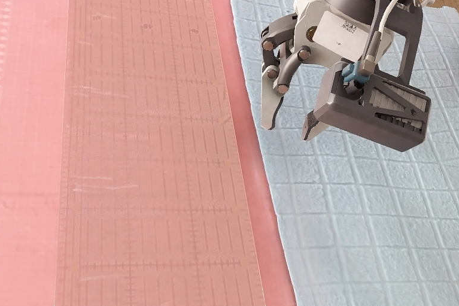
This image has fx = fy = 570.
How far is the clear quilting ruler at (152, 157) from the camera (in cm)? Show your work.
True size ~ 15.0 cm
Opposite edges: (61, 157), (239, 157)
Size in pixels = 239 - 61 = 178 px
Distance = focal length * true size / size in pixels = 570 * 15.0 / 178 = 48.0 cm
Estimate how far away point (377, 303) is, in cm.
47.0
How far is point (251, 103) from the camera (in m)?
0.56
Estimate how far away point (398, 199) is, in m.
0.55
